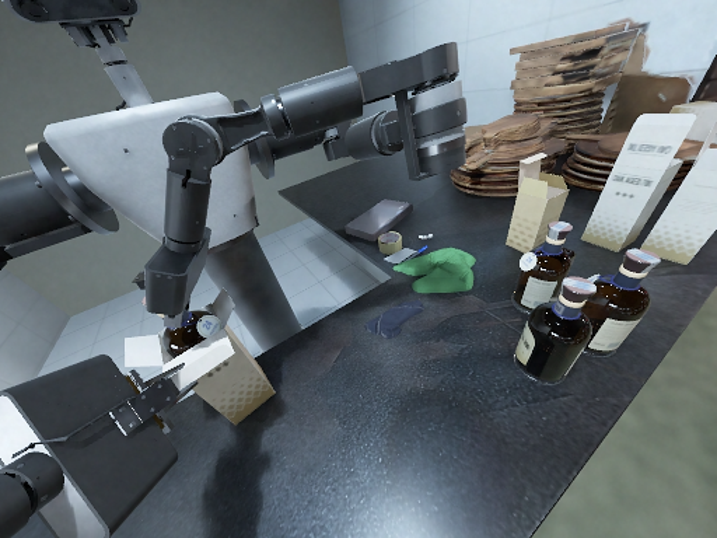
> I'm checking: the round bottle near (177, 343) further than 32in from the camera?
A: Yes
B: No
B: No
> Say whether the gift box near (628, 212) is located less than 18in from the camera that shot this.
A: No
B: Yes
A: No
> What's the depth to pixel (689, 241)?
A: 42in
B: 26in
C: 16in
B: 26in
